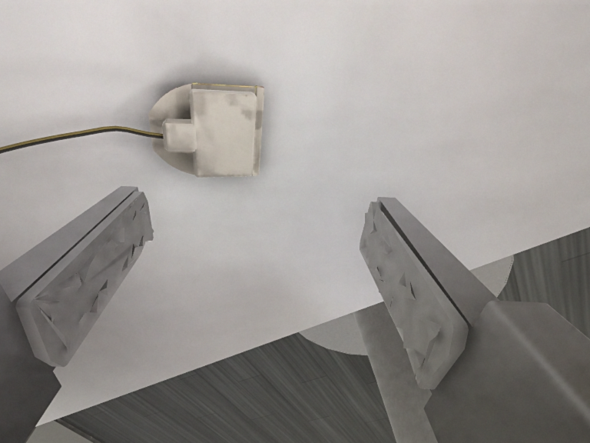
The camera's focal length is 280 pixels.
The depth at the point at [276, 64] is 10 cm.
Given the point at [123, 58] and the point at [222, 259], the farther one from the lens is the point at [222, 259].
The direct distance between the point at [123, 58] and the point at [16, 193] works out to 9 cm.
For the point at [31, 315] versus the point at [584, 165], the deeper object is the point at [584, 165].
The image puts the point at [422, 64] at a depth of 11 cm.
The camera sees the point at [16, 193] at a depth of 12 cm.
